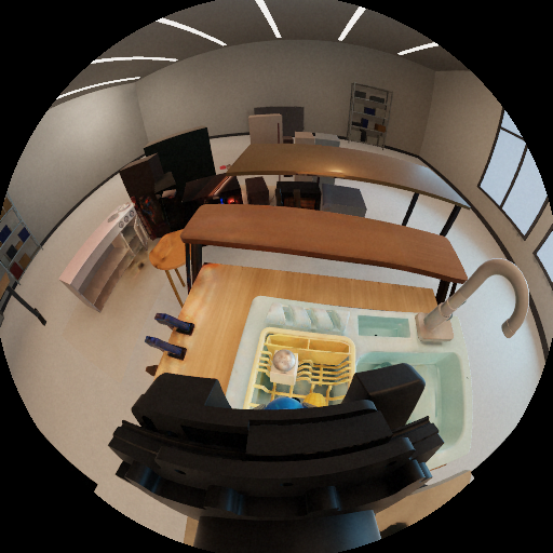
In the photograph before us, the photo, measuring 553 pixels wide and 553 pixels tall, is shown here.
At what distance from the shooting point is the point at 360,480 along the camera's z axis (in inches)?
0.83

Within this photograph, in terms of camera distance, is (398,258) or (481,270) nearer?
(481,270)

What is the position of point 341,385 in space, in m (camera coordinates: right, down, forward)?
(0.089, 0.148, 0.227)

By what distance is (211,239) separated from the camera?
0.369m

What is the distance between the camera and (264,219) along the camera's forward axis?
0.402 meters

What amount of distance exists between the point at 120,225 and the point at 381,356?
198.8 centimetres

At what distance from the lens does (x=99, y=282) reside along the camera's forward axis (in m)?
1.251

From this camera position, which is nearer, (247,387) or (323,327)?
(247,387)

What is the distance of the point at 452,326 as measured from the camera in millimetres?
232

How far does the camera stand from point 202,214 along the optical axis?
43.0 cm

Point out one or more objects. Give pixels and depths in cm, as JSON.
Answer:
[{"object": "stool", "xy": [166, 258], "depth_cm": 90.4}, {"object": "yellow dish rack", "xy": [313, 342], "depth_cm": 25.0}, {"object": "salt shaker", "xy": [285, 366], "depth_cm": 19.2}, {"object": "toy kitchen", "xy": [108, 242], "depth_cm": 122.8}, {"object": "faucet spout", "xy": [487, 266], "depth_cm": 12.6}]

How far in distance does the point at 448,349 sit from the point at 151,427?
1.234 ft

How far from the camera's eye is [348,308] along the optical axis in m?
0.280

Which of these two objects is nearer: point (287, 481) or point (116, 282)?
point (287, 481)

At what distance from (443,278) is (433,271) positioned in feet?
0.113

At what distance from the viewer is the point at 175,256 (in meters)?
0.910

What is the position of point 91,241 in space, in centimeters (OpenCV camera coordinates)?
(-163.4, -31.0, 114.8)

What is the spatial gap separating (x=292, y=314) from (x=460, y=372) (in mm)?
312
